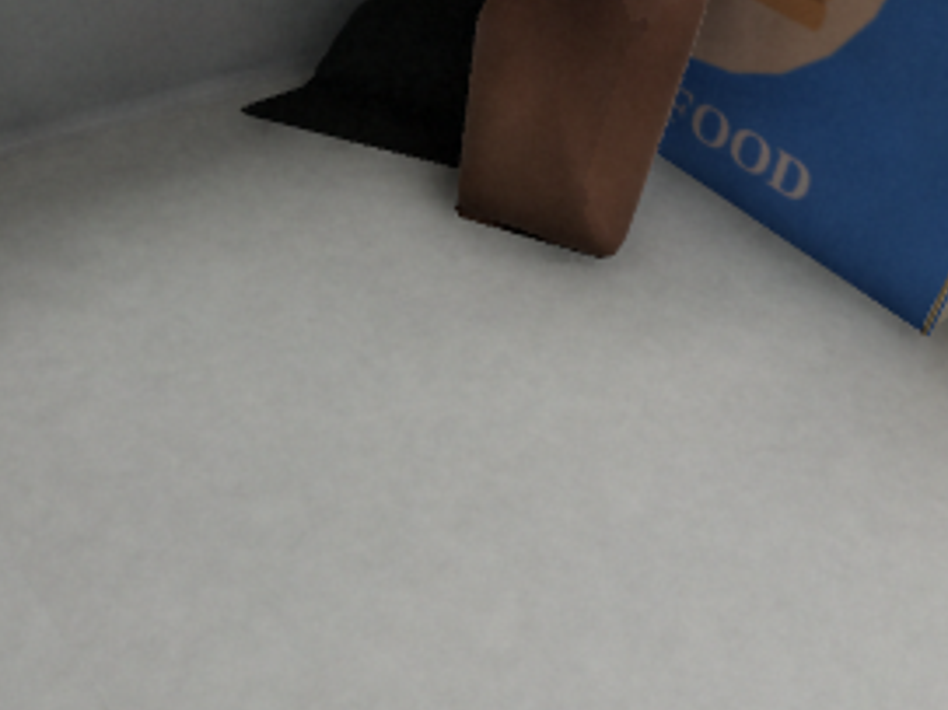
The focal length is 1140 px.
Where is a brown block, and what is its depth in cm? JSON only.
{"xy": [620, 43], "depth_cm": 29.2}
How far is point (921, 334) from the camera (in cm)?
32.4
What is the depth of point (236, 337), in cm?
28.1
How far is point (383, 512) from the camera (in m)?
0.246
